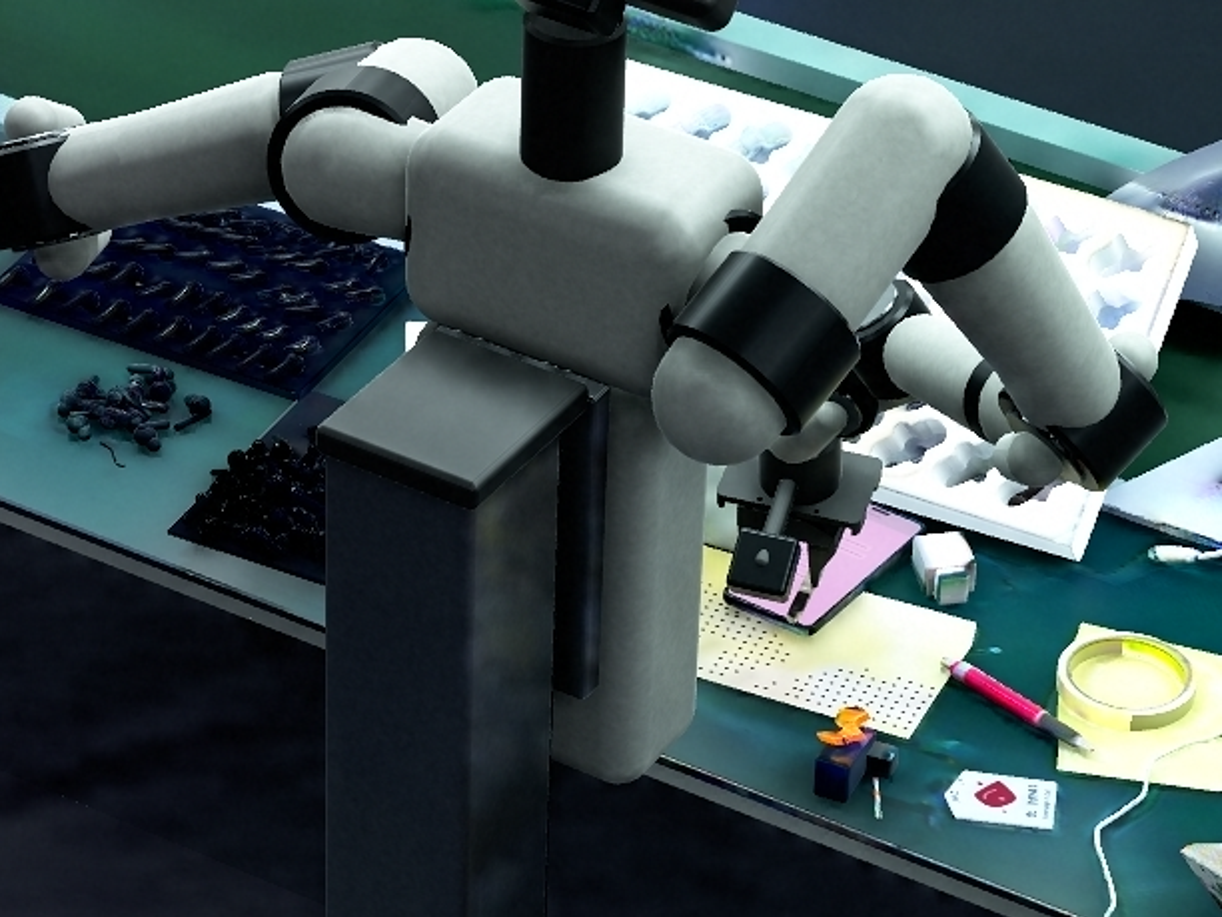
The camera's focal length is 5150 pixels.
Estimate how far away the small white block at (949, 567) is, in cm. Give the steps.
True span ≈ 4.4 cm
Opposite edges: (914, 571), (975, 565)
Span in pixels = √((975 − 914)² + (571 − 565)²) = 61 px
Distance from the camera = focal length × true span / span in pixels = 5150 × 4.4 / 61 = 371.5 cm
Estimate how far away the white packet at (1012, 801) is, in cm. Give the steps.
True span ≈ 7.3 cm
Opposite edges: (944, 793), (1053, 807)
Span in pixels = √((1053 − 944)² + (807 − 793)²) = 110 px
Distance from the camera = focal length × true span / span in pixels = 5150 × 7.3 / 110 = 341.8 cm
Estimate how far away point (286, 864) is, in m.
4.530
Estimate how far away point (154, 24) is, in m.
4.268
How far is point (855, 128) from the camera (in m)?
2.930
